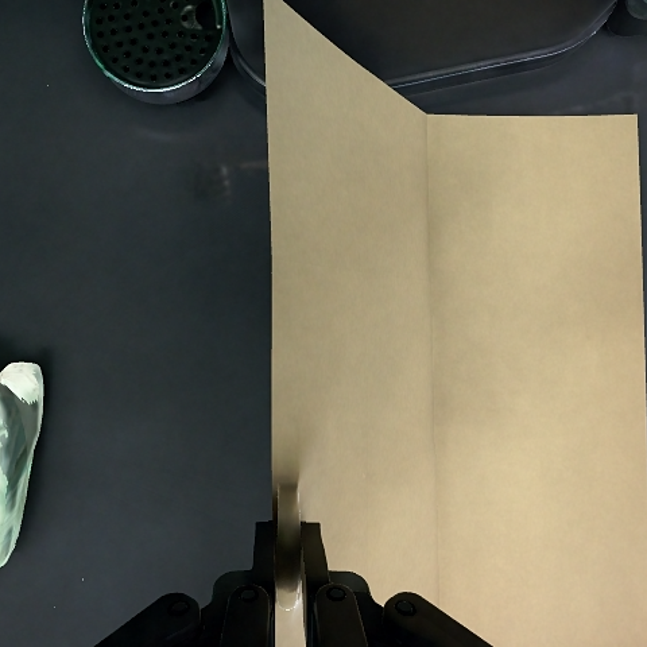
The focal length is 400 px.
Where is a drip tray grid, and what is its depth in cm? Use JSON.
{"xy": [144, 42], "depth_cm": 24.7}
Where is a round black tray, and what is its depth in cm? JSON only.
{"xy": [144, 95], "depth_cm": 24.8}
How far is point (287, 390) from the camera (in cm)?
16.8
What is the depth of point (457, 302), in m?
0.268
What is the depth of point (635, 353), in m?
0.271
